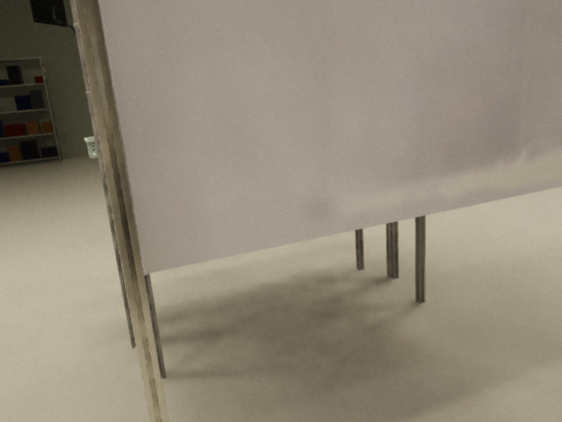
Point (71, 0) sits 1.5 m from the camera.
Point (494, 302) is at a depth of 2.0 m.
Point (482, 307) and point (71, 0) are 1.9 m apart.
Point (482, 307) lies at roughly 2.0 m from the camera.
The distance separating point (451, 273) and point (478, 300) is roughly 0.3 m.
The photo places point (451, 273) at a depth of 2.3 m.
